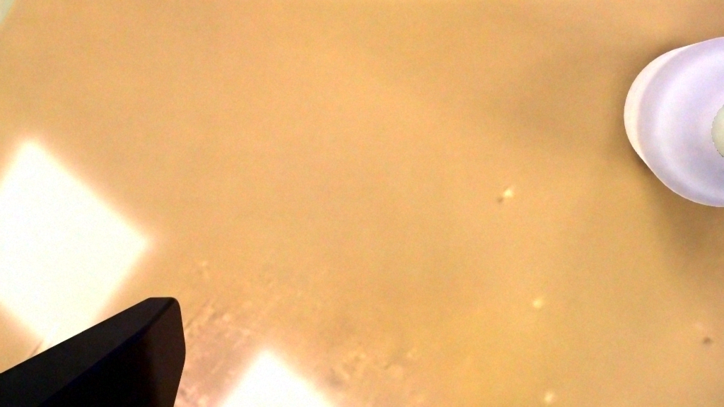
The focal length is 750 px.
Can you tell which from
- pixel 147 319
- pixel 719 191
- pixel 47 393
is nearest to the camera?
pixel 47 393

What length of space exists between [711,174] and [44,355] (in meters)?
0.138

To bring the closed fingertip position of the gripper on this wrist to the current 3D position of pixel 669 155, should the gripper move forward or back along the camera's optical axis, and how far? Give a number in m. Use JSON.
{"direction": "forward", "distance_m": 0.061}

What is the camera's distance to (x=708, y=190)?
16.9cm

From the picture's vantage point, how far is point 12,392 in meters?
0.076

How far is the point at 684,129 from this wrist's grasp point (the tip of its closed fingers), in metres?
0.086

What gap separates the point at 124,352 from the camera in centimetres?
8.9

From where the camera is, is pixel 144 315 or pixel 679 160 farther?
pixel 679 160

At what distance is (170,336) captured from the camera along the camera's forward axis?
104 mm

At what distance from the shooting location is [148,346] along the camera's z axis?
95 millimetres

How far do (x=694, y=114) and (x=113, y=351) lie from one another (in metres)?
0.129

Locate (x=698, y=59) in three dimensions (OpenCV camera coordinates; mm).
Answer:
(75, -32, 167)

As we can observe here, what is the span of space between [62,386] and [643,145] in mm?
146

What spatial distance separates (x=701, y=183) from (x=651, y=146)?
0.046 feet

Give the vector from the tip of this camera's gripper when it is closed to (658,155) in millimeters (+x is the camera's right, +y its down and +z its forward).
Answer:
(55, -29, 64)

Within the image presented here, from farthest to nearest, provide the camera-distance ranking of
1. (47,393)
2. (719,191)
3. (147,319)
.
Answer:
1. (719,191)
2. (147,319)
3. (47,393)

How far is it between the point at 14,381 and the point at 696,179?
14.5cm

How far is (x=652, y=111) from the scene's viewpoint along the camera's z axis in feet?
0.568

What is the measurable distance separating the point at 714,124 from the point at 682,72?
0.062ft

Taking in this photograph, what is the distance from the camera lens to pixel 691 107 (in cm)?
16.2

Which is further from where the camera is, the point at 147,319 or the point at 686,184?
the point at 686,184

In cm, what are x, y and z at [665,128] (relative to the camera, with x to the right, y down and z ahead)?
(6.8, -1.7, 16.9)

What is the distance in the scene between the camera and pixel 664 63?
0.183 m

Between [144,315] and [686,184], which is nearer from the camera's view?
[144,315]

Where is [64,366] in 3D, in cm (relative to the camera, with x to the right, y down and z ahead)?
(-3.3, 1.8, 8.3)

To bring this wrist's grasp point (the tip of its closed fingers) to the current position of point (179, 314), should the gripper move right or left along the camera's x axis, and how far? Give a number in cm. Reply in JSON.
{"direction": "left", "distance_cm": 4.0}

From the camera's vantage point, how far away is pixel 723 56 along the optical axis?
16.4cm
